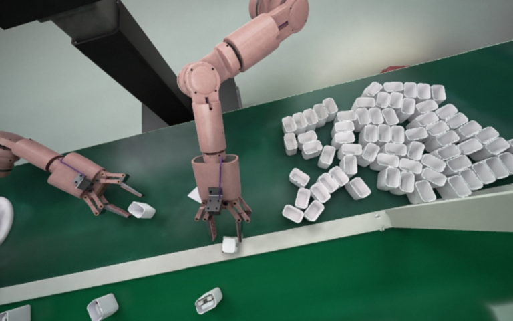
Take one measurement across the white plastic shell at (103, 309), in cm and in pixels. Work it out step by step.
Physical size ≈ 4.7 cm
Opposite edges: (98, 297), (106, 316)
Size in pixels = √((106 − 98)² + (316 − 297)²) = 21 px
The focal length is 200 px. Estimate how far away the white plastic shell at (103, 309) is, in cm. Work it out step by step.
Distance = focal length × physical size ÷ size in pixels = 200 × 4.7 ÷ 21 = 44.8 cm
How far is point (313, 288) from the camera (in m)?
0.440
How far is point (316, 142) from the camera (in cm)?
49.3
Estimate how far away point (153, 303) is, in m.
0.475
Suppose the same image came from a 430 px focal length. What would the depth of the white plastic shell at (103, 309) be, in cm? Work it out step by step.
Distance = focal length × physical size ÷ size in pixels = 430 × 4.7 ÷ 21 = 96.2 cm
